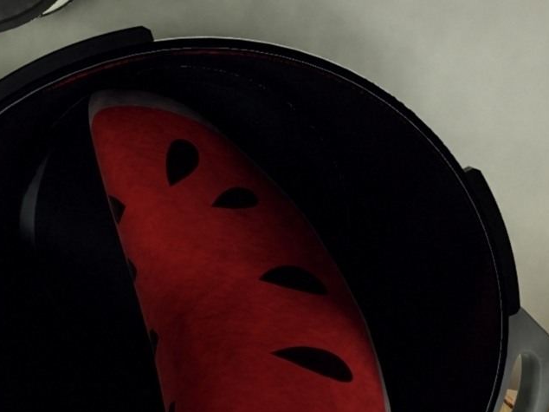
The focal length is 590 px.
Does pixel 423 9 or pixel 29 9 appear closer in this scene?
pixel 29 9

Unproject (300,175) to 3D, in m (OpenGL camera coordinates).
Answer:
(0.007, 0.009, -0.176)

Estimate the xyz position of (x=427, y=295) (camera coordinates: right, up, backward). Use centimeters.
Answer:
(3.6, -2.1, -14.0)

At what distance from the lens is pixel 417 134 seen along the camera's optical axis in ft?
0.323

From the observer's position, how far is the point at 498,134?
0.669 feet

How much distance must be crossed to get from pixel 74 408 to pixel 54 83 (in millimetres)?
107

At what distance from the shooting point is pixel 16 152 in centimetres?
14.8

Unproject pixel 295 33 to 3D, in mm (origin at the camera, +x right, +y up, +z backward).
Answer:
(6, 50, -175)

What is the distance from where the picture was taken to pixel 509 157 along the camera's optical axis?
208 mm

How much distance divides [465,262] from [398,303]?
40 mm

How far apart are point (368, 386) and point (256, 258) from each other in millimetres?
35

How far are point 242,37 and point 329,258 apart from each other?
71mm

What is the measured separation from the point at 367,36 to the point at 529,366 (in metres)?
0.104

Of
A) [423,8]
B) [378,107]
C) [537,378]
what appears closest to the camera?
[378,107]

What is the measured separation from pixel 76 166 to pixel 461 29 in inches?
4.87

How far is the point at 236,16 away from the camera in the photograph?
0.169 meters

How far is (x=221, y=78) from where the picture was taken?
163mm

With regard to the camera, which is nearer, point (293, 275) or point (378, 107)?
point (378, 107)

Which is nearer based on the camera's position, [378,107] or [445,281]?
[378,107]

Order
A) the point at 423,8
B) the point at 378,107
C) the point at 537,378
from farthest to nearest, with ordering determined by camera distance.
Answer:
the point at 423,8, the point at 537,378, the point at 378,107

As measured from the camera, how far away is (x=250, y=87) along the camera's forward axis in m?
0.165

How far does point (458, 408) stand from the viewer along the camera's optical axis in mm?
124

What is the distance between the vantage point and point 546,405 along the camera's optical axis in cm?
12.6
